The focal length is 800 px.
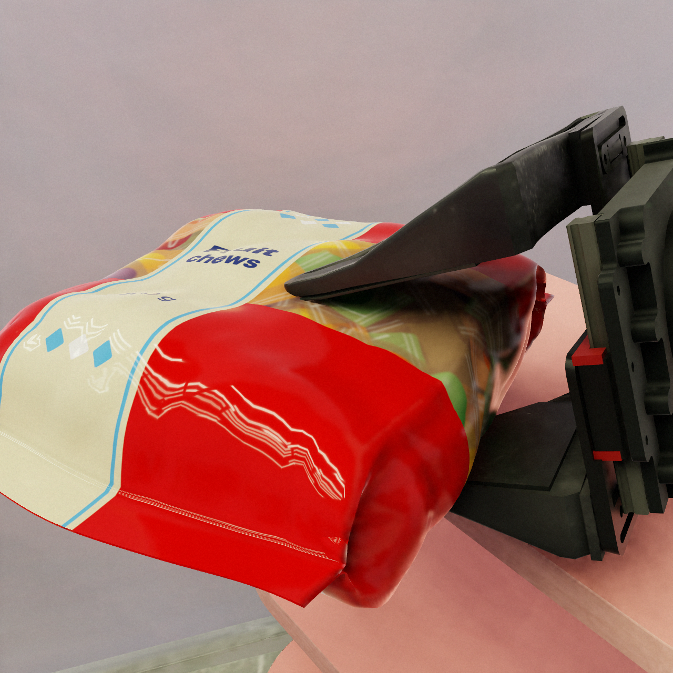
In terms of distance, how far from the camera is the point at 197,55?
0.487 metres

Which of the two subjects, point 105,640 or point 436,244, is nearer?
point 436,244

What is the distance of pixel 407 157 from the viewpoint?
555mm

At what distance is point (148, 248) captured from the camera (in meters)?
0.533

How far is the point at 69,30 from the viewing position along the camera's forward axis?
1.516 ft

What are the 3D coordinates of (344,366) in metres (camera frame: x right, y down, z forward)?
(0.002, 0.008, 0.207)

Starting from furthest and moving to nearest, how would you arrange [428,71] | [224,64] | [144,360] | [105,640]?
1. [105,640]
2. [428,71]
3. [224,64]
4. [144,360]

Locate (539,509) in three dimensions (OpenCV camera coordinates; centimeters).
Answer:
(5.5, 4.7, 21.7)

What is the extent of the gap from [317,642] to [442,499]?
0.265 meters

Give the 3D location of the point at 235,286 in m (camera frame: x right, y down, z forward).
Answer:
(-0.030, -0.015, 0.241)

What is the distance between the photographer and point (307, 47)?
50.3cm

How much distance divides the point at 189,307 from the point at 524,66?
0.411 m

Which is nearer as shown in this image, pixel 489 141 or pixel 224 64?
pixel 224 64

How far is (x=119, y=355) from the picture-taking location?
200mm

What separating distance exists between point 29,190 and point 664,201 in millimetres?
399

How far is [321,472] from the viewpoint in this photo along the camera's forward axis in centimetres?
17.5

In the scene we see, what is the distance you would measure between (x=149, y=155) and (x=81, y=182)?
0.045m

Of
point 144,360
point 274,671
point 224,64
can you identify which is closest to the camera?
point 144,360

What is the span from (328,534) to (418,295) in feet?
0.298

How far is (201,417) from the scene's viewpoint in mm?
187

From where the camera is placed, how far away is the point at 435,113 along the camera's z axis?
1.790ft

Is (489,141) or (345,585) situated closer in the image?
(345,585)

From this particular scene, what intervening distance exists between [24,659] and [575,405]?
613 millimetres
